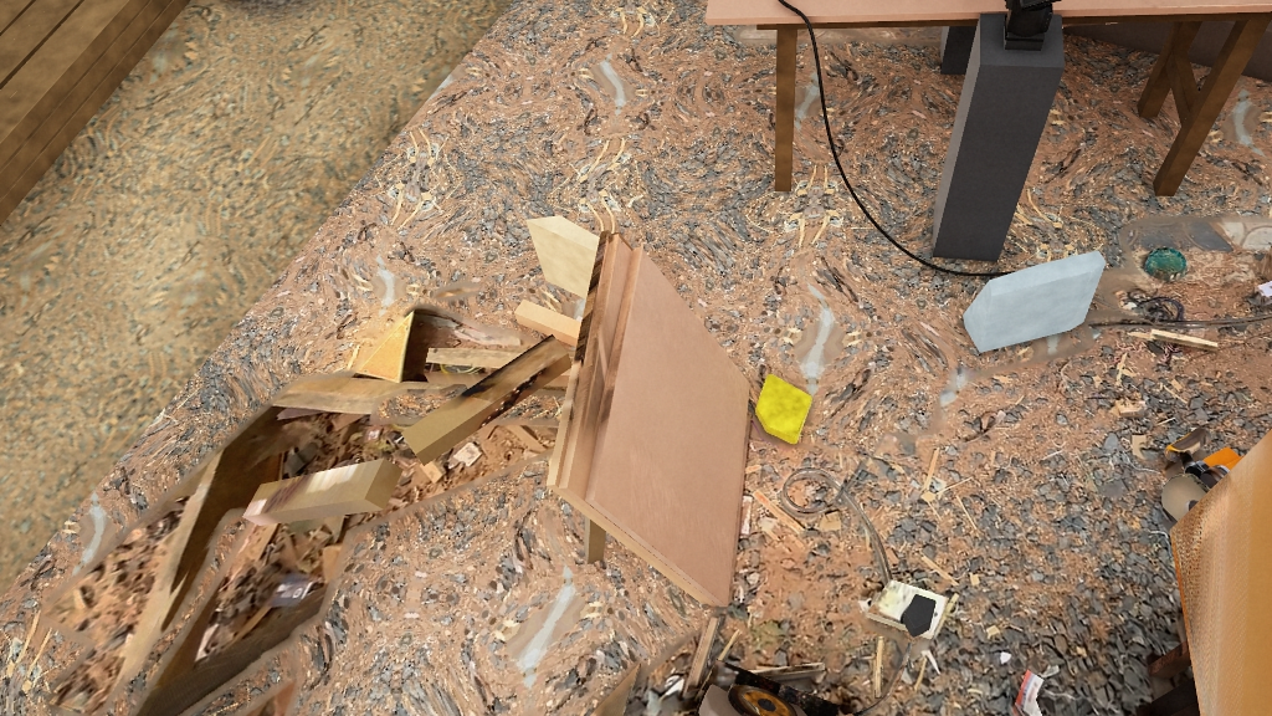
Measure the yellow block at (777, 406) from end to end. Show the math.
Actual span: about 10.3 cm
Edges: (758, 400), (805, 417)
Span in the image = sqrt((805 - 758)^2 + (417 - 400)^2) = 50 px
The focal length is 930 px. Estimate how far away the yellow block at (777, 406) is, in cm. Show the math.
Depth = focal length * actual span / span in the image = 930 * 10.3 / 50 = 191.6 cm
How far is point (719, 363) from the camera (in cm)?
185.4
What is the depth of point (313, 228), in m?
2.399
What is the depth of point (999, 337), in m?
1.930
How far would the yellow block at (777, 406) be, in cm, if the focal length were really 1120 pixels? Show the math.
Depth = focal length * actual span / span in the image = 1120 * 10.3 / 50 = 230.7 cm
